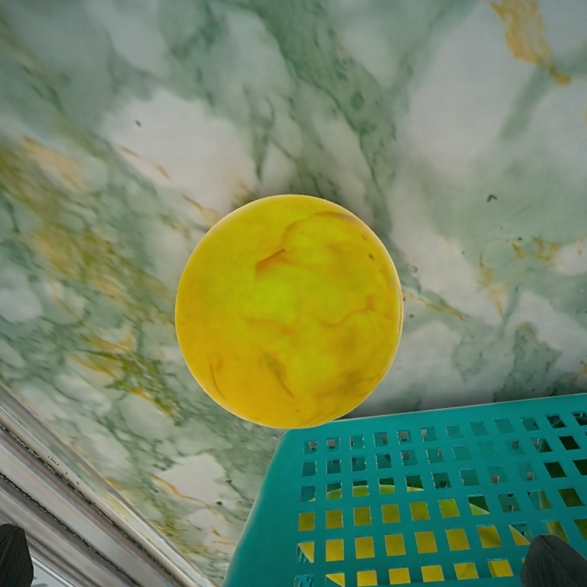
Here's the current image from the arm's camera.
what correction lines the end effector up with the round yellow fruit? horizontal and vertical
a) right 1 centimeter and down 3 centimeters
b) right 1 centimeter and up 3 centimeters
b) right 1 centimeter and up 3 centimeters
Lateral offset, tool tip to the spot at (96, 458)?
a) left 10 centimeters
b) right 10 centimeters
a) left 10 centimeters
In this picture, the spot at (369, 479) is left of the gripper or right?
a) right
b) left
a) right
